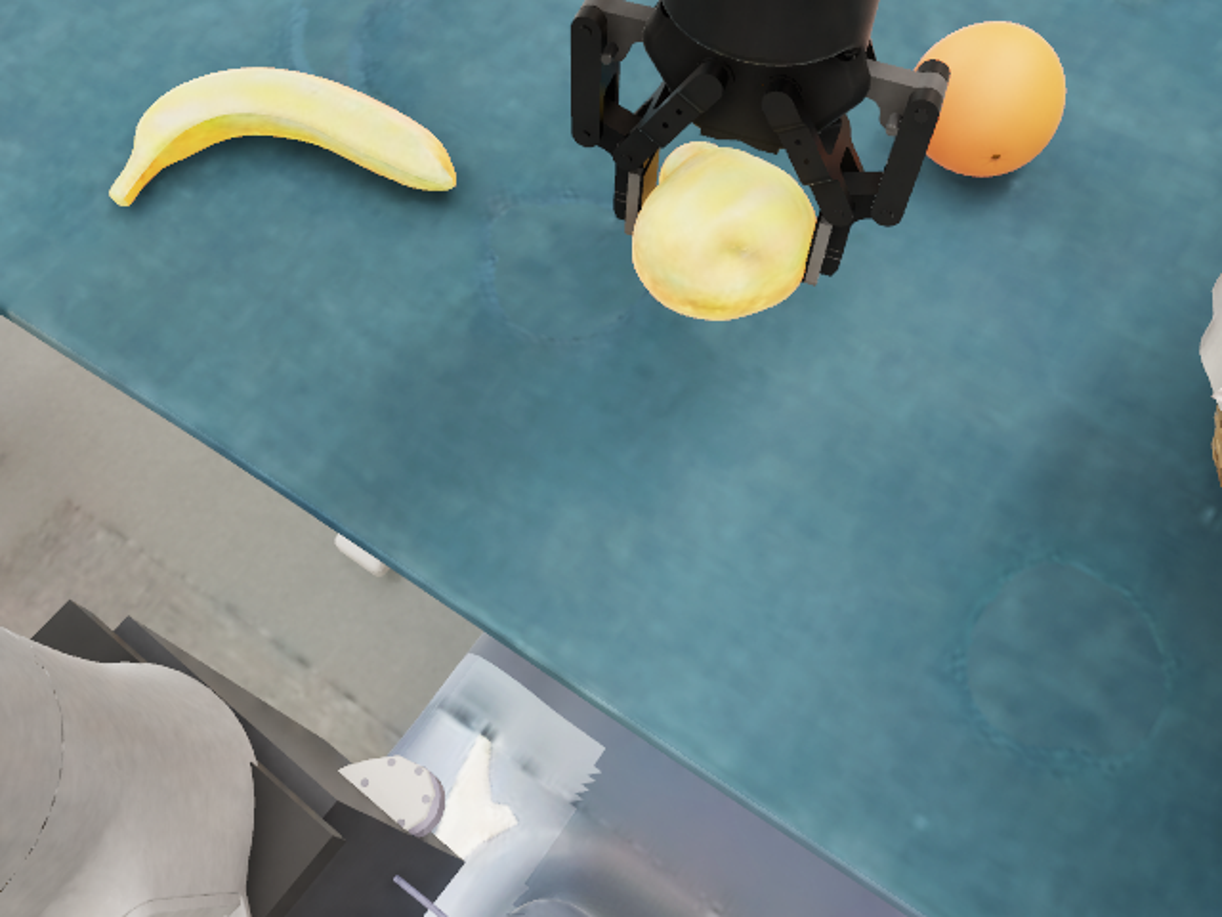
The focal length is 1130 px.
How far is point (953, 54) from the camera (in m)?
0.558
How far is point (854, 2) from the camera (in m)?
0.359
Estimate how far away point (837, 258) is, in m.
0.466
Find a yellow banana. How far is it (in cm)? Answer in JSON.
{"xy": [281, 102], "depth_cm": 62.3}
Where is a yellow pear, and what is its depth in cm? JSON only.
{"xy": [728, 234], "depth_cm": 44.9}
